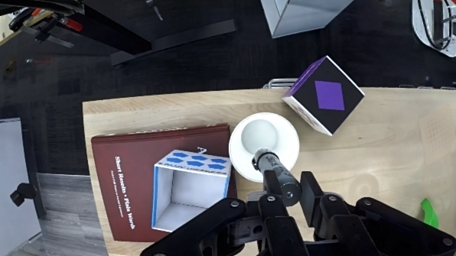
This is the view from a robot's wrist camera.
* **left or right from the jaws to the green arch block at (430, 219):** right
* **the green arch block at (430, 219) vertical alignment error from the gripper's centerline, hand camera (cm):** 19.1 down
* **axial distance tip to the green arch block at (430, 219) (cm):** 17.3
